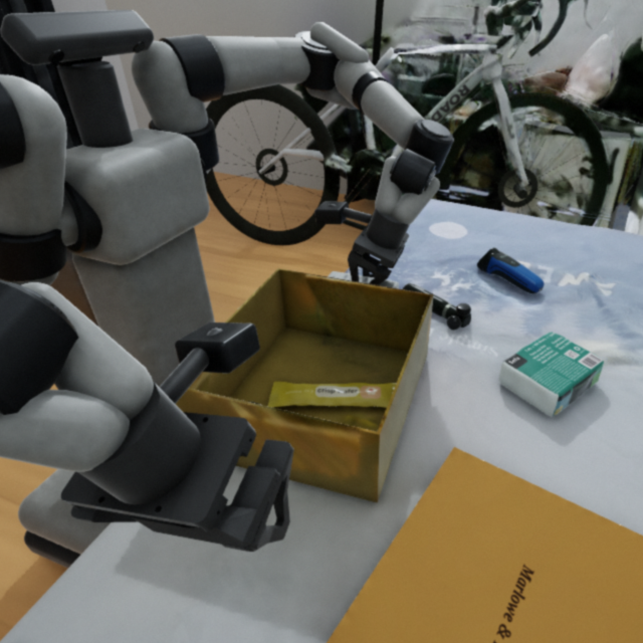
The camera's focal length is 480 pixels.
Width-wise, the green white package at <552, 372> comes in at 4.2 inches.
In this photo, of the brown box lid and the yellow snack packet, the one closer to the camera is the brown box lid.
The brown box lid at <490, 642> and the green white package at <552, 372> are 14.7 inches apart.
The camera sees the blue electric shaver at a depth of 35.8 inches.
